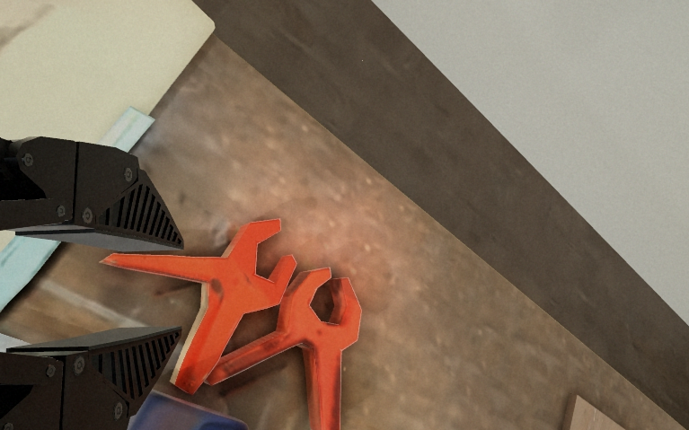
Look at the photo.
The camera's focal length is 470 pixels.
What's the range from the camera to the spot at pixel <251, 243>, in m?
0.313m
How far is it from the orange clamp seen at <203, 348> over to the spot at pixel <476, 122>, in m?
1.480m
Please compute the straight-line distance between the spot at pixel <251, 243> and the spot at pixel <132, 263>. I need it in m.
0.074m
